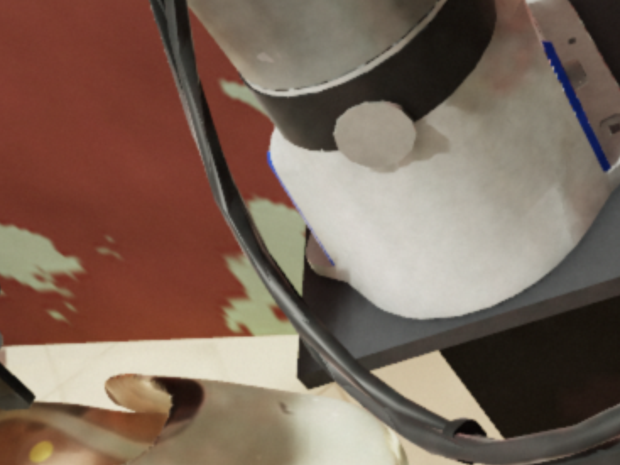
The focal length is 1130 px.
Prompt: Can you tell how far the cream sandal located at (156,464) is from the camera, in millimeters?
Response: 517

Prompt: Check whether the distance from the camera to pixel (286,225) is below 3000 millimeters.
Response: yes

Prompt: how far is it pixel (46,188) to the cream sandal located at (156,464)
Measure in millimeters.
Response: 1460

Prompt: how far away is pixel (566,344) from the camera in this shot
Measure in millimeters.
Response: 635

